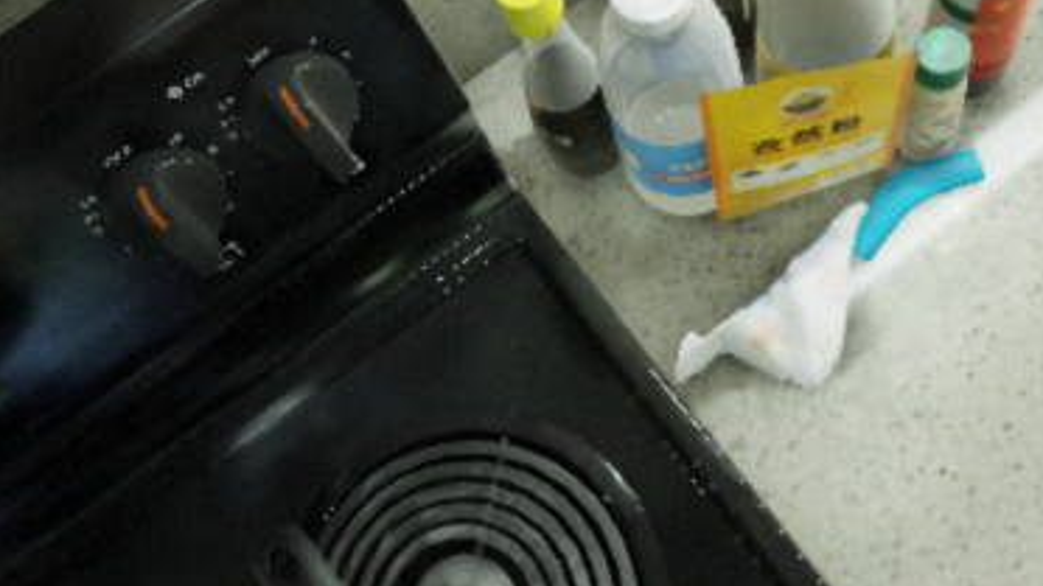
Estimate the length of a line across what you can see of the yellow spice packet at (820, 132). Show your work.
Real span ~ 11.5 cm
Opposite edges: (709, 158), (905, 113)
Span in pixels = sqrt((905 - 709)**2 + (158 - 113)**2) = 201 px
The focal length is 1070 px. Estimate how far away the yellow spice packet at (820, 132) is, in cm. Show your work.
Distance = focal length * real span / span in pixels = 1070 * 11.5 / 201 = 61.2 cm
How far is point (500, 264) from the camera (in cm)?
67.6
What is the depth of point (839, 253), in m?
0.636
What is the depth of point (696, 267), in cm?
70.3
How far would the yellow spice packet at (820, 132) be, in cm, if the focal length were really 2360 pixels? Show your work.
Distance = focal length * real span / span in pixels = 2360 * 11.5 / 201 = 135.0 cm
